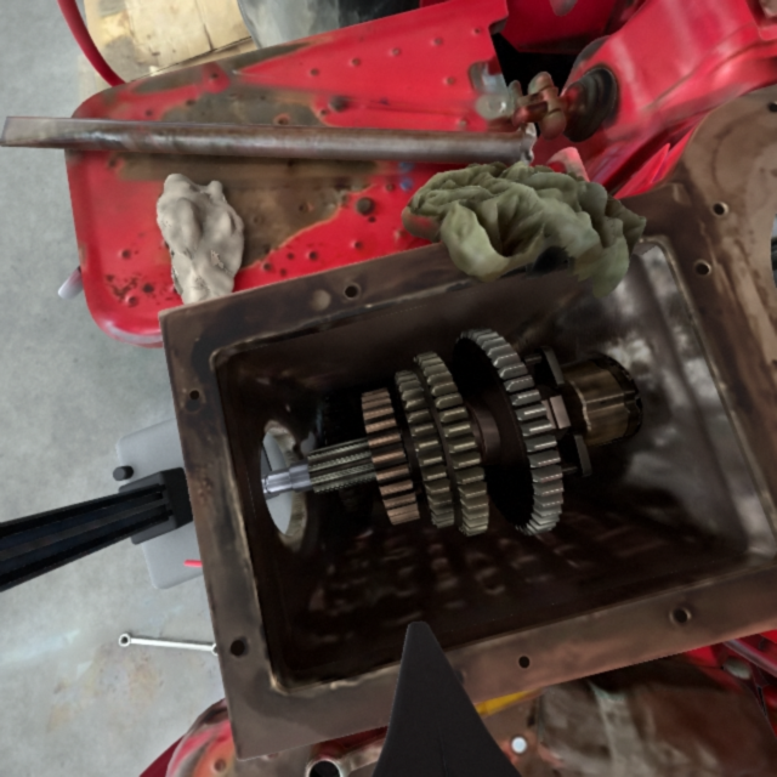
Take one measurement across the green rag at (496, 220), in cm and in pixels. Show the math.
Physical size ≈ 15.6 cm
Edges: (405, 207), (637, 241)
Apparent size = √((637 − 405)² + (241 − 207)²) = 234 px
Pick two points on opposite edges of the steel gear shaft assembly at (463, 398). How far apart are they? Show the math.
Physical size ≈ 17.4 cm
Edges: (434, 524), (480, 326)
Apparent size = √((480 − 434)² + (524 − 326)²) = 203 px
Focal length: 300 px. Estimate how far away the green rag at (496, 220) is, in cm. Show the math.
Distance = focal length × physical size / apparent size = 300 × 15.6 / 234 = 20.0 cm
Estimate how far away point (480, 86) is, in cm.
28.6
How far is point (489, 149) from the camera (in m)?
0.25
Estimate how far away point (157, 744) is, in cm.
97.1
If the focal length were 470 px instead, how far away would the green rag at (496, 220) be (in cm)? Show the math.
Distance = focal length × physical size / apparent size = 470 × 15.6 / 234 = 31.3 cm
